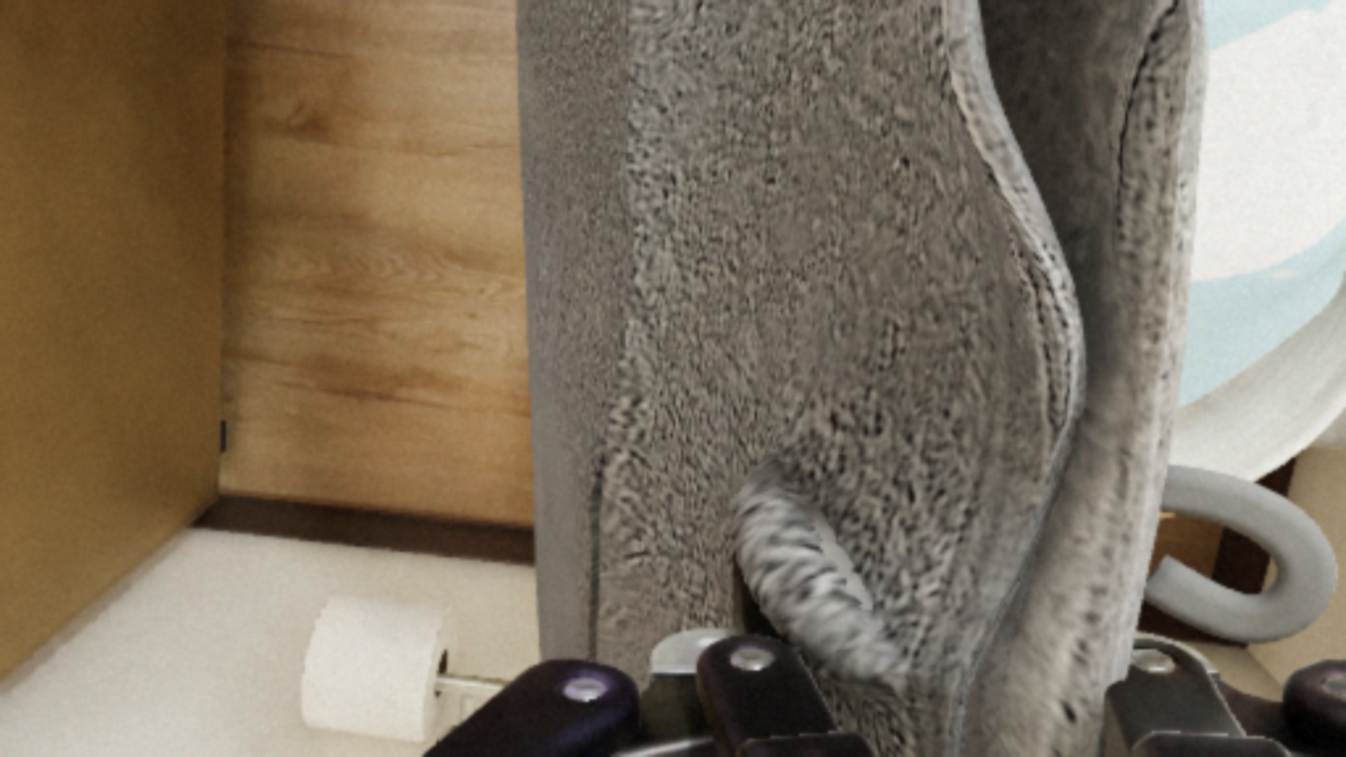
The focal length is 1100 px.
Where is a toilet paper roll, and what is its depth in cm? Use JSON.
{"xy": [382, 671], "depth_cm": 91.6}
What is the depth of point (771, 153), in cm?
16.5
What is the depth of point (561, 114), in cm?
28.1
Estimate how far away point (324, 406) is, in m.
1.415
